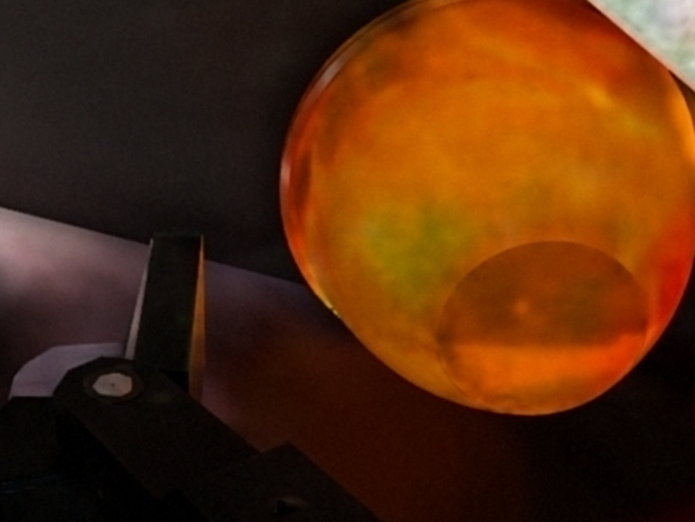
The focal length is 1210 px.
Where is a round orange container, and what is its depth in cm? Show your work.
Position in the image: (515, 107)
Opposite edges: (330, 58), (668, 324)
Size in pixels = √((668 − 330)² + (324 − 58)²) = 430 px
Physical size ≈ 7.0 cm
Distance from the camera = focal length × physical size / size in pixels = 1210 × 7.0 / 430 = 19.7 cm
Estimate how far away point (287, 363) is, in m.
0.217
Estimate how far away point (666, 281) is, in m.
0.180
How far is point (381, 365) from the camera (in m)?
0.229
